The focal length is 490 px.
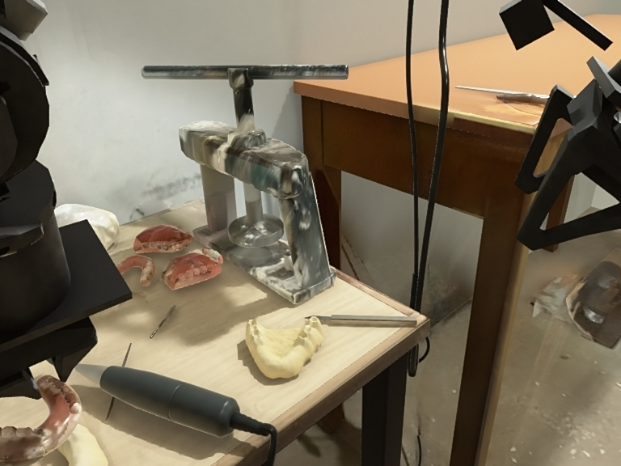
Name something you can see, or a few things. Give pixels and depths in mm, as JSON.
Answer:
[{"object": "pliers", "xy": [511, 96], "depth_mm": 595}, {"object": "grey dental drill handpiece", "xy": [196, 406], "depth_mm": 327}, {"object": "red dental model", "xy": [163, 235], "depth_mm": 539}, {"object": "yellow plaster dental mold", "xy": [279, 347], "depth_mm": 401}]

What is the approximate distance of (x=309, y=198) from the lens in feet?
1.451

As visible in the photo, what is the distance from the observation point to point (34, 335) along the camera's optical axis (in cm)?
24.5

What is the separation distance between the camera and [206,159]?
0.493m

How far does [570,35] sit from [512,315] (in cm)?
74.4

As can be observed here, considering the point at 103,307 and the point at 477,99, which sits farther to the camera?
the point at 477,99

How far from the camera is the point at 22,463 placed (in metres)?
0.275

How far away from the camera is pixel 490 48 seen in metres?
0.955

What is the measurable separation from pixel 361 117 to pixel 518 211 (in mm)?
253

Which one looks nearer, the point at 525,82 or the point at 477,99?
the point at 477,99

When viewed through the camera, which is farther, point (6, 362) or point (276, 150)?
point (276, 150)

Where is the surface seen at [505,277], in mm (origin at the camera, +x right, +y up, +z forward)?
(241, -55, 610)

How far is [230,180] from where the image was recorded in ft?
1.791

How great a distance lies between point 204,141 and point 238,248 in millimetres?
121

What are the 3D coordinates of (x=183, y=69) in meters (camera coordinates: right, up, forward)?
(-0.114, 0.147, 0.443)

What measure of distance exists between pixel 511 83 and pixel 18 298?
66.4 centimetres

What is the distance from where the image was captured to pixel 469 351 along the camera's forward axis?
2.289 ft

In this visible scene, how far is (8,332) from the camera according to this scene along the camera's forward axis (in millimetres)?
240
